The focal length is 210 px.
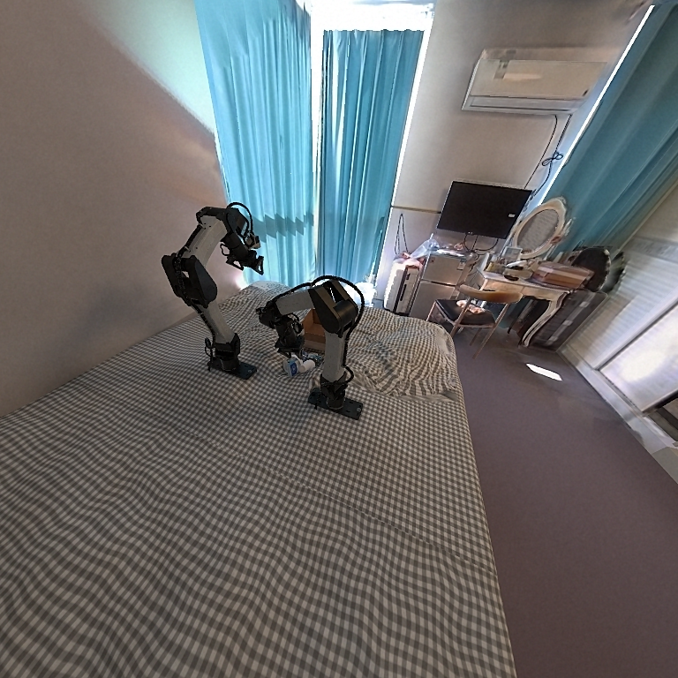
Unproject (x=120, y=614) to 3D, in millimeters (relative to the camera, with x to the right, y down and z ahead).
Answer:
(-430, 543, 408)

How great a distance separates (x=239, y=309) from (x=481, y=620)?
1.534m

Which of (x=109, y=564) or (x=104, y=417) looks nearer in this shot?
(x=109, y=564)

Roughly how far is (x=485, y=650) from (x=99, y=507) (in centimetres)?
92.6

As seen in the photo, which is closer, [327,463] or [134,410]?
[327,463]

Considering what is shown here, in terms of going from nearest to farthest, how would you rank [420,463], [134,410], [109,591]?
1. [109,591]
2. [420,463]
3. [134,410]

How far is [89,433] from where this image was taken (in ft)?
2.181

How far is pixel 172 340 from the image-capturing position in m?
1.050

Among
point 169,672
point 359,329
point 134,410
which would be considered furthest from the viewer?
point 359,329

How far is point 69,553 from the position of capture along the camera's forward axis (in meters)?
0.457

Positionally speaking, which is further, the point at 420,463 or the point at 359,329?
the point at 359,329

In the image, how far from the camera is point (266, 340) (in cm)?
101.6

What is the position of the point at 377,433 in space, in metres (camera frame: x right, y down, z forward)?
(0.131, 0.320, 0.706)

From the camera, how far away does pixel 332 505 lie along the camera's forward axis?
57.5cm

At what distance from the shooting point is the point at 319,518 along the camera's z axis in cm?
55.1

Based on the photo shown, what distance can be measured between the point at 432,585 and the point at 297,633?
11.98 inches

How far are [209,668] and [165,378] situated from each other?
31.05 inches

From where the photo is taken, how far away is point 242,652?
38.9 cm

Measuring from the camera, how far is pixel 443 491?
62.2 centimetres

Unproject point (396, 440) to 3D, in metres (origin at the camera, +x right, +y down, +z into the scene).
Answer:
(0.197, 0.345, 0.708)

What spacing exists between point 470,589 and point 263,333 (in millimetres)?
1092

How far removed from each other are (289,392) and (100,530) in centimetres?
55.2

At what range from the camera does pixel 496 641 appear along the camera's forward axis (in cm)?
42.0
